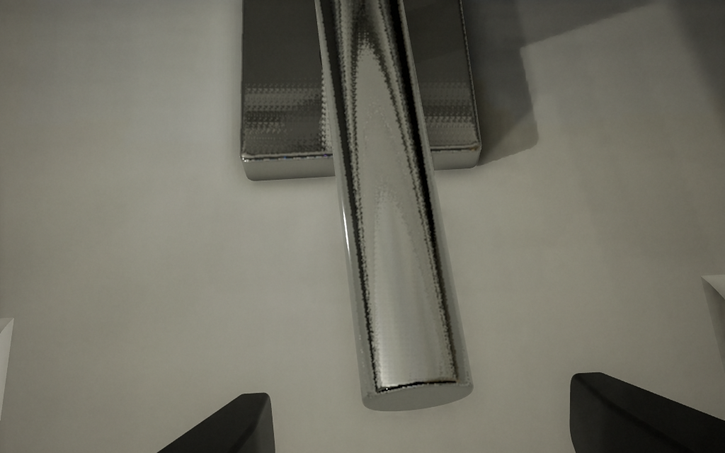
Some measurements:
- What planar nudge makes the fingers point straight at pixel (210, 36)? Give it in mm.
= left 51 and up 55
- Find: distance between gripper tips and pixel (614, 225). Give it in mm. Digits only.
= 107
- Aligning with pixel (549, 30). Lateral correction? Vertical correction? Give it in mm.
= right 50 and up 57
